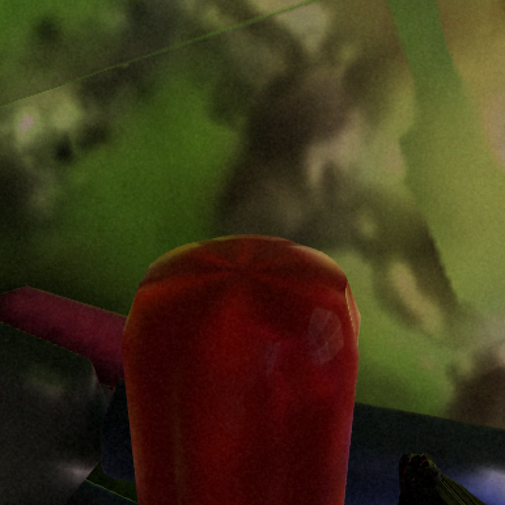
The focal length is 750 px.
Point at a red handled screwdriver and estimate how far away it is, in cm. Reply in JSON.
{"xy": [257, 398], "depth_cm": 8.5}
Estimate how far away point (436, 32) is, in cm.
13.5
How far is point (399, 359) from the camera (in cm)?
16.2
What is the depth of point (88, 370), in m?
0.138
